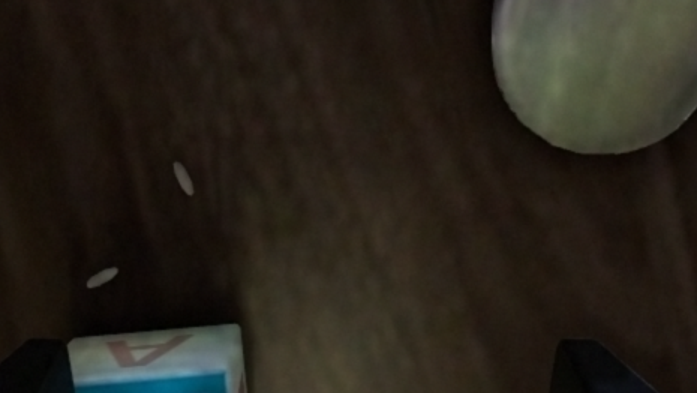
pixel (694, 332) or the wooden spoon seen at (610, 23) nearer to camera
wooden spoon seen at (610, 23)
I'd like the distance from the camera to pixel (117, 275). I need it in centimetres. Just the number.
16.7
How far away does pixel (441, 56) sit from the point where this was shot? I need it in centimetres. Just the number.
16.6
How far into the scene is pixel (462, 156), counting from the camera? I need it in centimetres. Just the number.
16.8
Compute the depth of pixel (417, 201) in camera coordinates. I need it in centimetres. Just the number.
16.8
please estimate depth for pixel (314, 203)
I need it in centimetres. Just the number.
16.7
